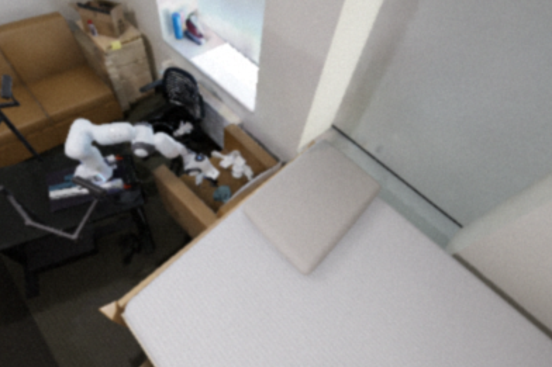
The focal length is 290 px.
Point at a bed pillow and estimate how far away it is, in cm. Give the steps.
Pixel: (307, 215)
Endpoints: (281, 170), (346, 234)
Apparent size = √((346 − 281)² + (234 − 170)²) = 91 px
Actual size ≈ 45.8 cm
Distance from the camera = focal length × actual size ÷ apparent size = 290 × 45.8 ÷ 91 = 146.0 cm
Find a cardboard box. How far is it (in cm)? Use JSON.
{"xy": [111, 14], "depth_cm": 264.1}
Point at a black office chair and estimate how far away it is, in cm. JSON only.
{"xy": [165, 90], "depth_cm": 261.5}
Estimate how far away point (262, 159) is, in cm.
229.1
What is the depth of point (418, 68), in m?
1.683
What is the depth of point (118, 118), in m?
3.195
